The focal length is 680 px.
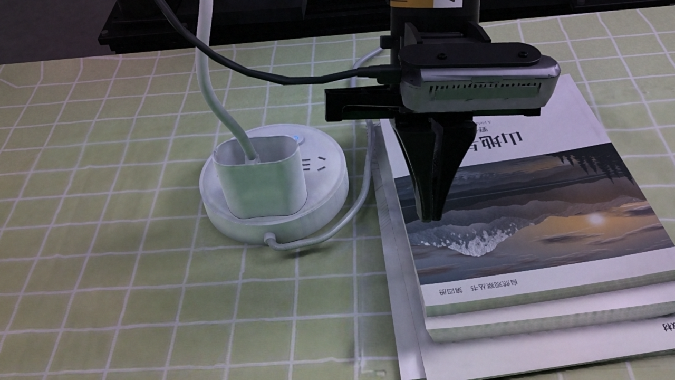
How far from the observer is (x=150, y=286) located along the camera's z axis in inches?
22.35

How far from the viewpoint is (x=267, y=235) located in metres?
0.571

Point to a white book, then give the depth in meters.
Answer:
[547, 317], 0.475 meters

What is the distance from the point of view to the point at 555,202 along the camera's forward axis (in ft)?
1.748

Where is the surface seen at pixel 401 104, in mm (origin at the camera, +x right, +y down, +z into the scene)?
(41, -55, 435)

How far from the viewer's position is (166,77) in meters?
0.790

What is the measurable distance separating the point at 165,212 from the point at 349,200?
0.564 feet

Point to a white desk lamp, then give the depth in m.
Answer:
[294,179], 0.548 m

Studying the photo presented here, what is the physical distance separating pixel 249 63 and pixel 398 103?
0.394m

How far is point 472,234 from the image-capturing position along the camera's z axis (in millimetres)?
518

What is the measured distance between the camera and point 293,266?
22.30 inches

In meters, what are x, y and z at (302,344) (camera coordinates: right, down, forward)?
(-0.026, 0.116, 0.511)

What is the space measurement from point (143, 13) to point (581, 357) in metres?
0.663

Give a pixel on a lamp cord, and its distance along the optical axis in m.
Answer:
(275, 247), 0.563 m

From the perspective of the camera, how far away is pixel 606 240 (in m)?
0.500

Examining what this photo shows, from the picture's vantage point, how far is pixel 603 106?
0.667 metres

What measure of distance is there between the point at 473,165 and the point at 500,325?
5.88 inches

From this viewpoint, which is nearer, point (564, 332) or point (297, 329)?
point (564, 332)

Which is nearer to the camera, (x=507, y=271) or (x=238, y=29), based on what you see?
(x=507, y=271)
